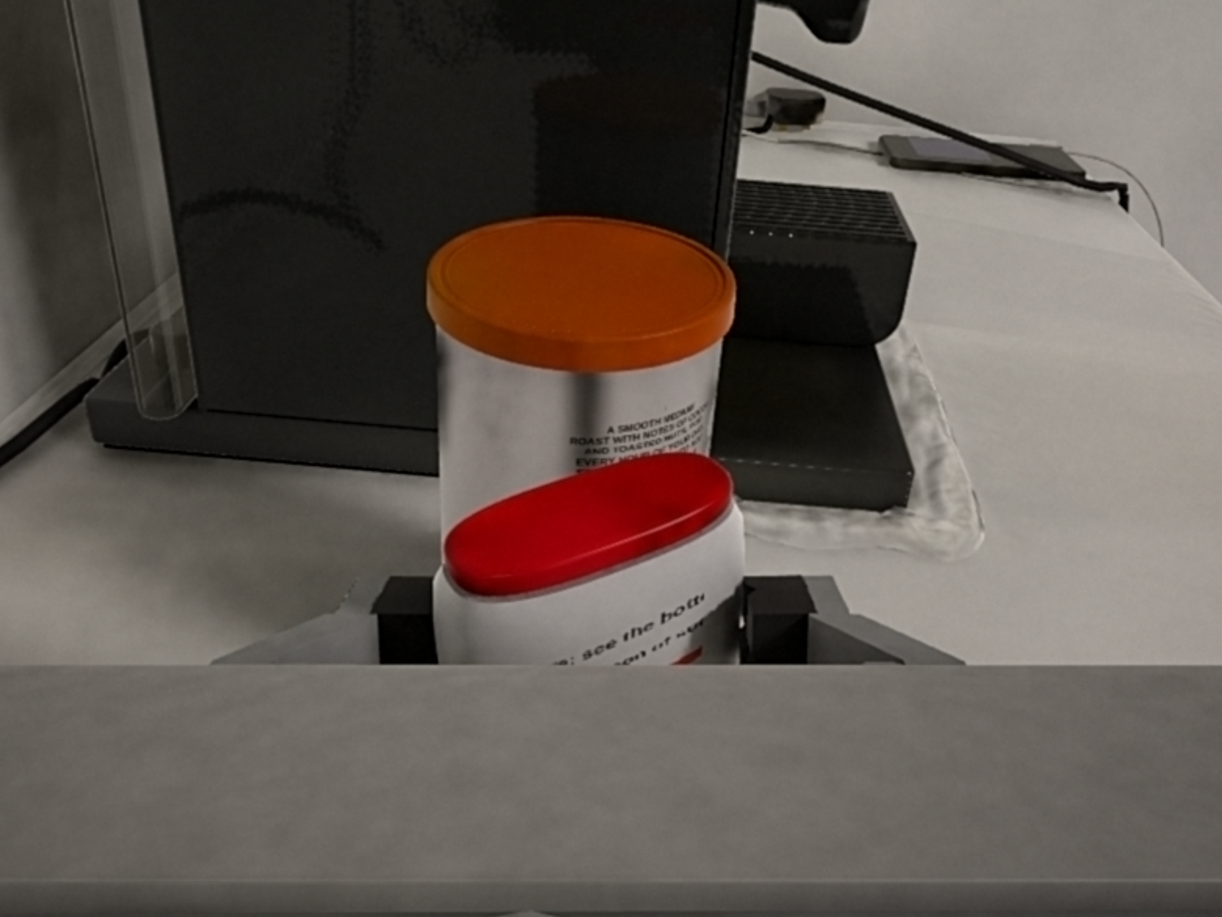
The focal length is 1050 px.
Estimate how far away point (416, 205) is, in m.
0.350
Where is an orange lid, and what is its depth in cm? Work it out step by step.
Pixel: (667, 282)
Edge pixels: (427, 294), (734, 294)
Apparent span = 734 − 427 = 307 px
Physical span ≈ 7.3 cm
Depth = focal length × physical span / apparent span = 1050 × 7.3 / 307 = 25.0 cm
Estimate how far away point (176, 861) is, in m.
0.086
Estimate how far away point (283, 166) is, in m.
0.347
